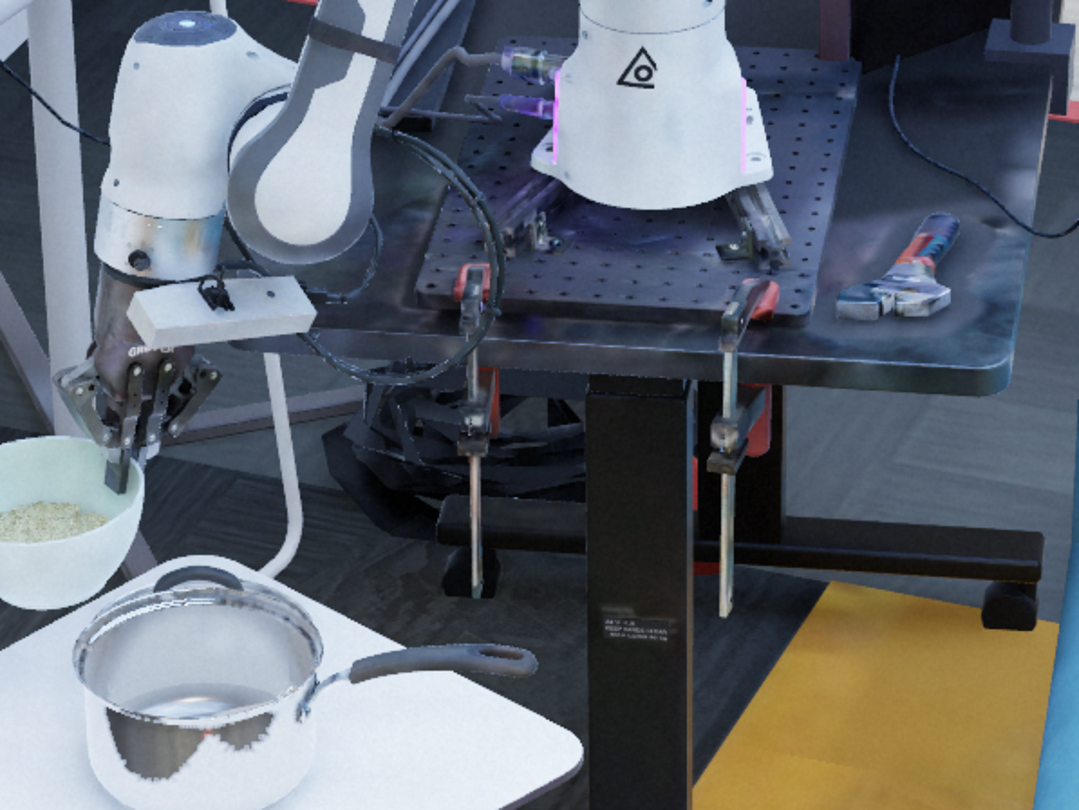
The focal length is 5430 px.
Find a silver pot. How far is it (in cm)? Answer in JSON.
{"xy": [156, 673], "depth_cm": 387.7}
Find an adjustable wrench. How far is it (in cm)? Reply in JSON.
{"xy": [908, 284], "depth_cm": 411.2}
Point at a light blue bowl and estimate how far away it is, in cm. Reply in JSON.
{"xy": [44, 478], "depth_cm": 395.6}
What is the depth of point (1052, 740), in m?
4.24
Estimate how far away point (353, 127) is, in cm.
369.2
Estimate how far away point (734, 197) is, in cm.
420.5
